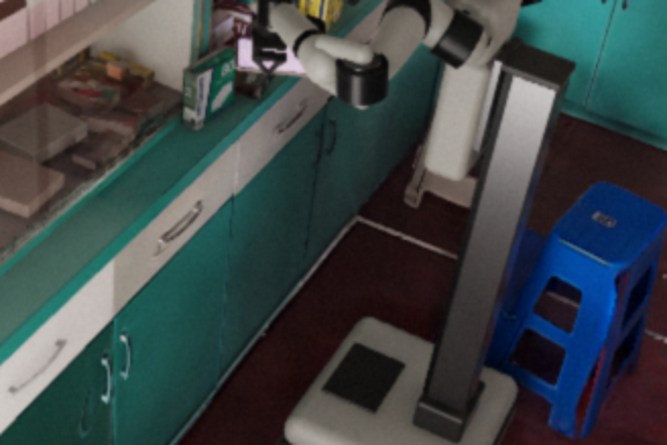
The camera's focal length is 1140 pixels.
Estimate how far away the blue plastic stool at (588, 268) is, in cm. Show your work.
True span ≈ 62.0 cm
Edge pixels: (549, 402), (614, 185)
Span in the image = √((614 − 549)² + (402 − 185)²) = 227 px
Depth = focal length × true span / span in the image = 1140 × 62.0 / 227 = 311.4 cm
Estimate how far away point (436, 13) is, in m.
2.07
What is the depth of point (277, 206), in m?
2.93
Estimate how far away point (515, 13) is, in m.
2.26
